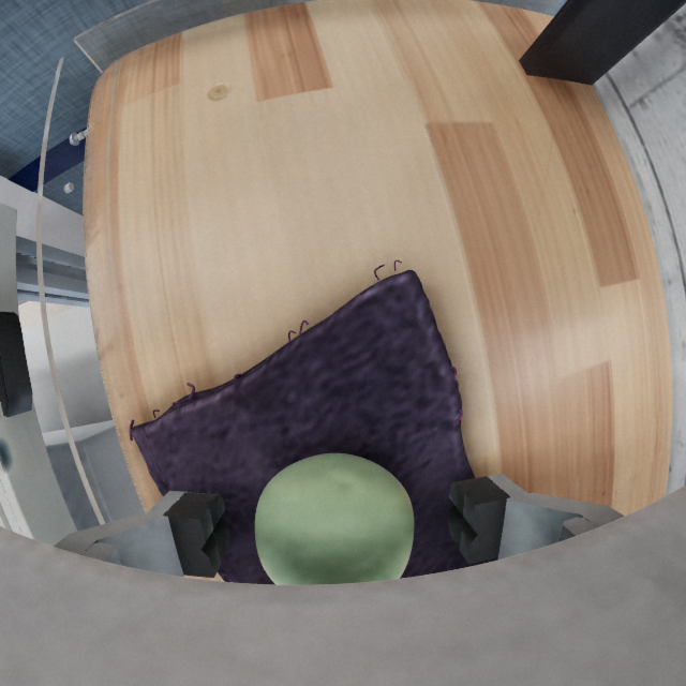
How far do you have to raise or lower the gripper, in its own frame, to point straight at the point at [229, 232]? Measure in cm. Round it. Move 8 centimetres up.
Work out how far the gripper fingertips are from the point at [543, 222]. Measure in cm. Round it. About 12 centimetres from the point at [543, 222].
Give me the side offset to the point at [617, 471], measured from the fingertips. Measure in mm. 128 millimetres right.
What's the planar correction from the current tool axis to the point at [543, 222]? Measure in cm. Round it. You'd move 8 centimetres right and 9 centimetres up.
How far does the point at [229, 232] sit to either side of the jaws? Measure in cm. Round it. That's 4 centimetres left.
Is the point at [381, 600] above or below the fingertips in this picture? The point at [381, 600] appears below the fingertips in the picture.
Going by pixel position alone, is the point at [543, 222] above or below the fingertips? The point at [543, 222] appears above the fingertips in the image.
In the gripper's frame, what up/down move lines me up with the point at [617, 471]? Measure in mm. It's 12 millimetres down.
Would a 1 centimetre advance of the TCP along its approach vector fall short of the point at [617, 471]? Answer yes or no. yes
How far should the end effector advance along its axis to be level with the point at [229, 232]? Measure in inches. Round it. 1 inch in the pointing direction.
